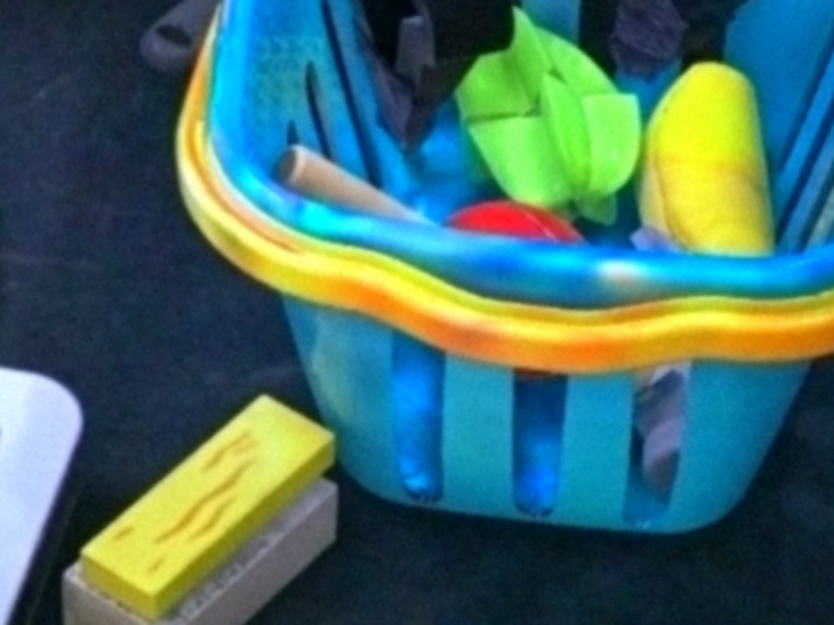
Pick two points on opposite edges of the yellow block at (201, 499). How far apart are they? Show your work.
Actual size ≈ 2.7 cm
Edges: (174, 468), (241, 544)
Size in pixels = √((241 − 174)² + (544 − 468)²) = 101 px
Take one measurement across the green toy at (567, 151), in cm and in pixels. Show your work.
Actual size ≈ 4.8 cm
Edges: (469, 128), (633, 167)
Size in pixels = √((633 − 469)² + (167 − 128)²) = 169 px
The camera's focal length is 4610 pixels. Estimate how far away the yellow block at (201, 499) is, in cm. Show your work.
Distance from the camera = focal length × actual size ÷ size in pixels = 4610 × 2.7 ÷ 101 = 123.2 cm
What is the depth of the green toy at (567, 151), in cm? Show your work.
Distance from the camera = focal length × actual size ÷ size in pixels = 4610 × 4.8 ÷ 169 = 130.9 cm
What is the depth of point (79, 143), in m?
1.352
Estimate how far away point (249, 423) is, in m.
1.219
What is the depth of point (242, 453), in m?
1.211
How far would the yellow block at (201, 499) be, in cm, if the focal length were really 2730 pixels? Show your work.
Distance from the camera = focal length × actual size ÷ size in pixels = 2730 × 2.7 ÷ 101 = 73.0 cm
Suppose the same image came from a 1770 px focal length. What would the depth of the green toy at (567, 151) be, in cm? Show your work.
Distance from the camera = focal length × actual size ÷ size in pixels = 1770 × 4.8 ÷ 169 = 50.3 cm
